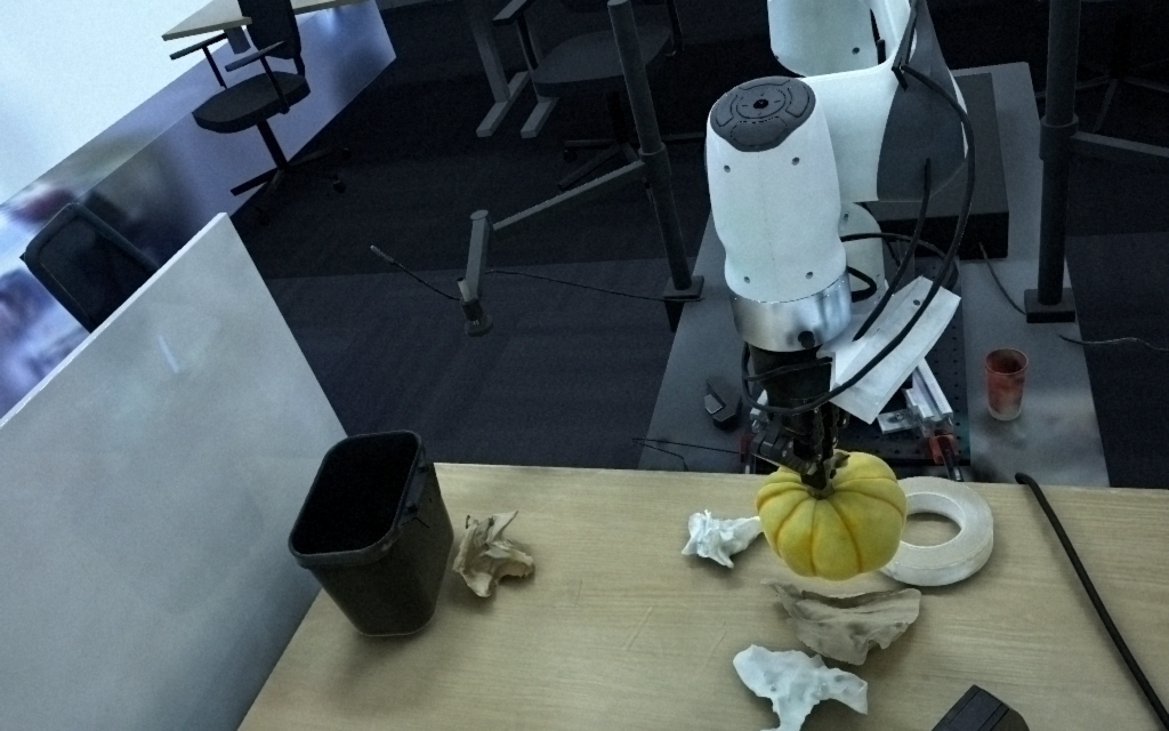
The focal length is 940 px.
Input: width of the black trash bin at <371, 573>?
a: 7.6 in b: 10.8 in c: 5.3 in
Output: a
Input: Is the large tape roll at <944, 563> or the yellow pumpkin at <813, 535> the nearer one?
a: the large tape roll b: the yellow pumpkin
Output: b
